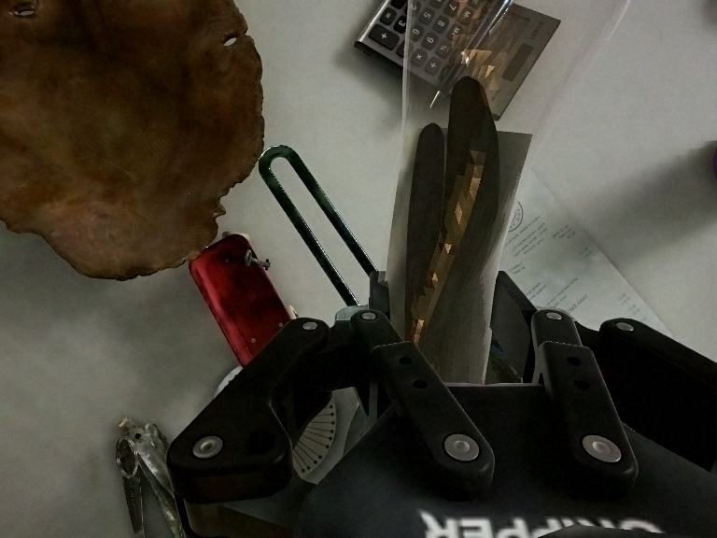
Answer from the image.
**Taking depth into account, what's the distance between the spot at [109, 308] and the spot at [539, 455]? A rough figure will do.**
~35 cm

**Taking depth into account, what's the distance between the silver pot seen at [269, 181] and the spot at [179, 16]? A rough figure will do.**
~19 cm

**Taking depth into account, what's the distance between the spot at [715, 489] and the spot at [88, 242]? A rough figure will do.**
~36 cm

